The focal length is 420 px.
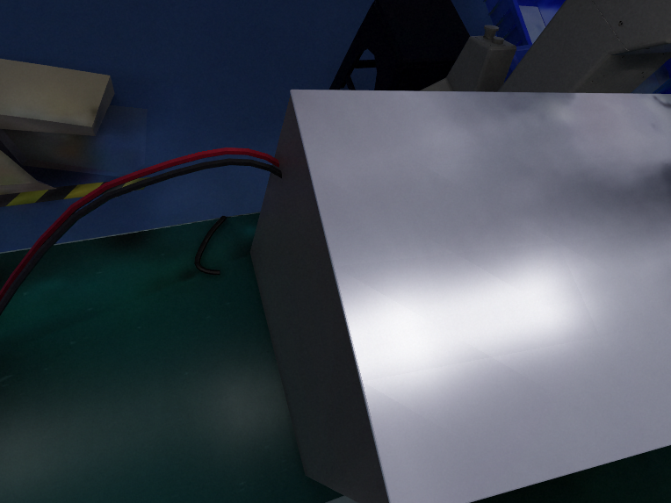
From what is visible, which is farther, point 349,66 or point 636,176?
point 349,66

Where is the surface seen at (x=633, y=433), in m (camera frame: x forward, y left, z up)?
(0.280, -0.201, -0.122)

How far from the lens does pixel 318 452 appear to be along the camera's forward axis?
16.03 inches

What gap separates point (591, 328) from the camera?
30.6 cm

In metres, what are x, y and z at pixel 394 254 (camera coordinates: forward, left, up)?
(0.296, -0.042, -0.002)

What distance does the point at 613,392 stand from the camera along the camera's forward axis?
289 mm

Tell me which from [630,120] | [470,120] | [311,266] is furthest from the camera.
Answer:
[630,120]

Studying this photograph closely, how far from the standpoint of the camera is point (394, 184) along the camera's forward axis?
0.32 meters

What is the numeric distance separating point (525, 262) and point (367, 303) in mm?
132

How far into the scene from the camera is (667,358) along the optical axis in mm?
310

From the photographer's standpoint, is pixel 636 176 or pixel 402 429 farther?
pixel 636 176

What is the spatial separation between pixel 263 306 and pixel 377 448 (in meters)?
0.36

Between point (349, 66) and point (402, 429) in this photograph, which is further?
point (349, 66)

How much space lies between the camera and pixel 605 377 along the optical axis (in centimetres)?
29.2

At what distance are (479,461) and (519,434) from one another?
3.3 centimetres

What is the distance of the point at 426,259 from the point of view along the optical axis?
29.9 centimetres

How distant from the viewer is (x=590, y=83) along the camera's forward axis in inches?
31.93

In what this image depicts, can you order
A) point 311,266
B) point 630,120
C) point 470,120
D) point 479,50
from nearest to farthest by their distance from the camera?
point 311,266
point 470,120
point 630,120
point 479,50

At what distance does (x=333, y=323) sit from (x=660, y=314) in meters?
0.26

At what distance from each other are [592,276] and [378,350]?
188 mm

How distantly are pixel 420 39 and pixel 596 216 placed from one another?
1.17m

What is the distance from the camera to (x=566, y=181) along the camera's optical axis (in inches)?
14.21

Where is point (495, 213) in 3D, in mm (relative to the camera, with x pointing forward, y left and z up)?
(330, -127, 30)
